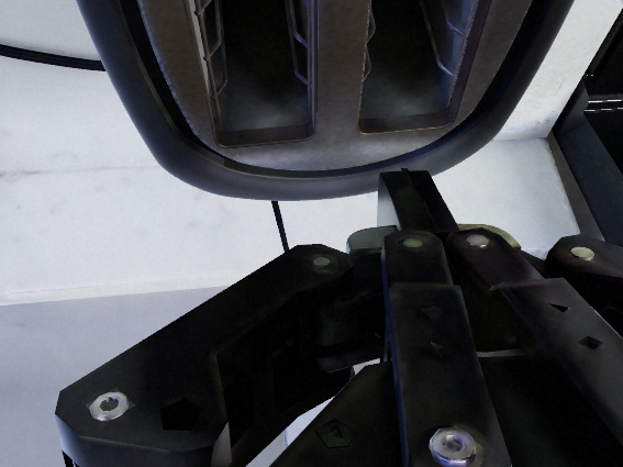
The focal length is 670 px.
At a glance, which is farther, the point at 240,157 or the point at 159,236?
the point at 159,236

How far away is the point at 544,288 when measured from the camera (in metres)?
0.106

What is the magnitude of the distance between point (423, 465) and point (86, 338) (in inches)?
19.13

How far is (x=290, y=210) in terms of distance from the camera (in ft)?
1.827

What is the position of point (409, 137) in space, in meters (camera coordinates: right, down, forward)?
(0.037, -0.036, 0.253)

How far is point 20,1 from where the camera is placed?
1.344 ft

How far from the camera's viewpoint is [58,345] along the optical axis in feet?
1.694

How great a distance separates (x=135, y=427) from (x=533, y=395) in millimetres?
54

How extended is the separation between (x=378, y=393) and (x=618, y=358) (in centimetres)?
3.3

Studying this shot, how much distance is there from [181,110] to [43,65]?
11.13 inches

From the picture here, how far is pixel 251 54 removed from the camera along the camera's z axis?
26.9 cm

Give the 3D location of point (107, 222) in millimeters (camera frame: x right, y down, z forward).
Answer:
(-165, -9, 543)

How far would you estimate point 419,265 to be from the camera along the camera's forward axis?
121 millimetres

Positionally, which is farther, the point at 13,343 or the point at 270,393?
the point at 13,343

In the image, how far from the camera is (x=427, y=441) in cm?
7.8

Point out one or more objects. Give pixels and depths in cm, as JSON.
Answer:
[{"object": "toaster power cord", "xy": [82, 64], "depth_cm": 45.4}]

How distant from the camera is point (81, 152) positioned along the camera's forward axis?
54.6 cm

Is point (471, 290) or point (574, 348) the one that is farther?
point (471, 290)
